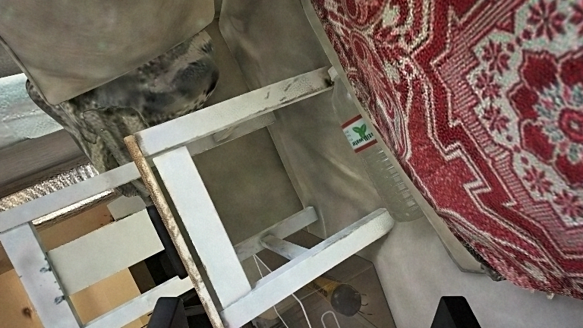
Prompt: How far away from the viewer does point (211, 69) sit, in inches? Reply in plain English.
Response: The camera sees point (211, 69) at a depth of 28.5 in.

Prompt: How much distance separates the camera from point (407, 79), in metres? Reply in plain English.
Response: The distance from the camera to point (407, 79) is 0.211 m.

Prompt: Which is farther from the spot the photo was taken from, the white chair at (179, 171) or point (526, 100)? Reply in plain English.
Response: Of the white chair at (179, 171) and point (526, 100), the camera is farther from the white chair at (179, 171).

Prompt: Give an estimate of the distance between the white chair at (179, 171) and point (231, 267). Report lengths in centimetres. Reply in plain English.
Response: distance from the white chair at (179, 171) to point (231, 267) is roughly 13.4 cm

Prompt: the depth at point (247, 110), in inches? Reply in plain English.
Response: In camera coordinates, point (247, 110) has a depth of 17.0 in.

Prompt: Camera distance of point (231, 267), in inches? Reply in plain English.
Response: Point (231, 267) lies at roughly 16.3 in from the camera.

